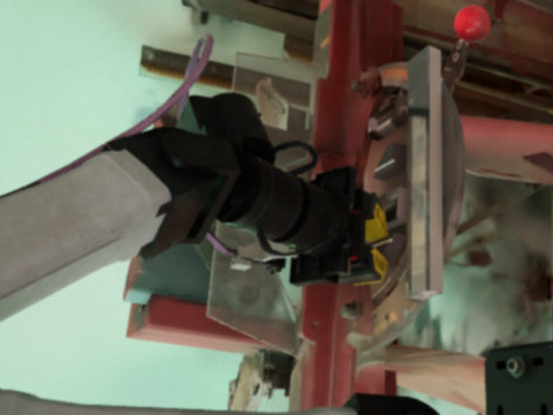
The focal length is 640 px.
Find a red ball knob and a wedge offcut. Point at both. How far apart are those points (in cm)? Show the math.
Red ball knob: at (477, 27), depth ≈ 72.6 cm
Wedge offcut: at (388, 163), depth ≈ 66.3 cm
Gap in the image plane ≈ 19.1 cm
Depth gap = 72.6 - 66.3 = 6.3 cm
Straight-line distance = sqrt(gap in the image plane^2 + depth gap^2) = sqrt(19.1^2 + 6.3^2) = 20.1 cm
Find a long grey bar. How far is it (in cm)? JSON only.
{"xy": [426, 172], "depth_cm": 60.2}
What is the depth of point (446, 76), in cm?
75.1
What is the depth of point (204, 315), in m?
0.747
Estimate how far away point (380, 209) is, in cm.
61.0
